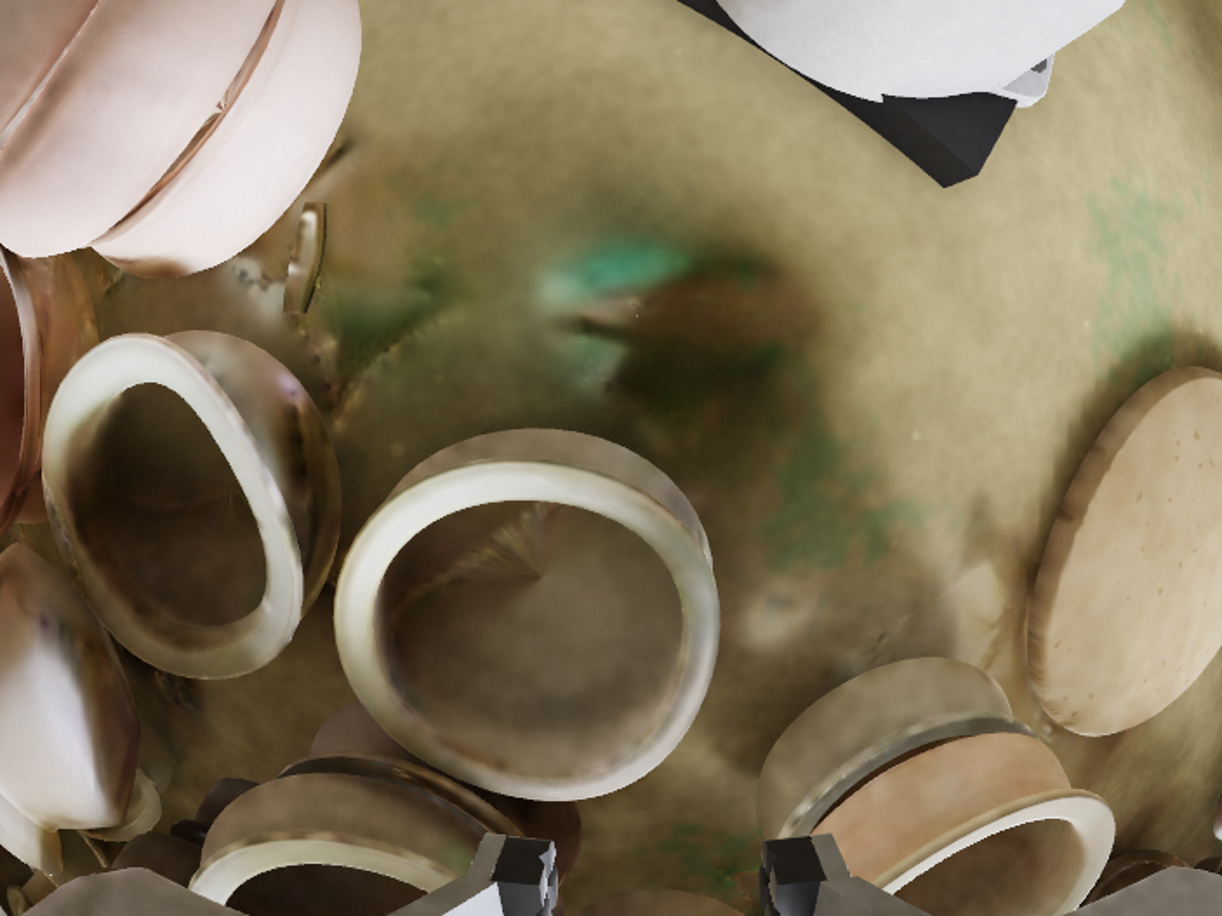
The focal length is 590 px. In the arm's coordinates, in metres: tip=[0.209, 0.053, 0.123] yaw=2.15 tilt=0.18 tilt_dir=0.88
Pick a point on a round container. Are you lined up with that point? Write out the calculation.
Round container: pixel (131, 478)
Spot straight below the gripper: (640, 610)
Gap right in the picture ≈ -0.236 m
Gap up in the picture ≈ 0.055 m
Picture right, in the arm's axes = (cos(yaw), sin(yaw)) = (cos(2.15), sin(2.15)) = (-0.547, 0.837)
Picture up, in the arm's axes = (-sin(yaw), cos(yaw)) = (-0.837, -0.547)
Move = gap right × picture right + gap up × picture up = -0.236 × (-0.547, 0.837) + 0.055 × (-0.837, -0.547) = (0.083, -0.228) m
Target = tip + move = (0.209, 0.053) + (0.083, -0.228) = (0.292, -0.175) m
Length of the move = √(0.083² + (-0.228)²) = 0.243 m
Lined up (within 0.02 m)? 0.243 ≥ 0.02, so no
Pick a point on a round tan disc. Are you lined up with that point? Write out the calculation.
Round tan disc: pixel (1144, 617)
Spot straight below the gripper: (640, 610)
Gap right in the picture ≈ 0.280 m
Gap up in the picture ≈ -0.032 m
Picture right, in the arm's axes = (cos(yaw), sin(yaw)) = (cos(2.15), sin(2.15)) = (-0.547, 0.837)
Picture up, in the arm's axes = (-sin(yaw), cos(yaw)) = (-0.837, -0.547)
Move = gap right × picture right + gap up × picture up = 0.280 × (-0.547, 0.837) + (-0.032) × (-0.837, -0.547) = (-0.126, 0.252) m
Target = tip + move = (0.209, 0.053) + (-0.126, 0.252) = (0.083, 0.305) m
Length of the move = √((-0.126)² + 0.252²) = 0.282 m
Lined up (within 0.02 m)? 0.282 ≥ 0.02, so no
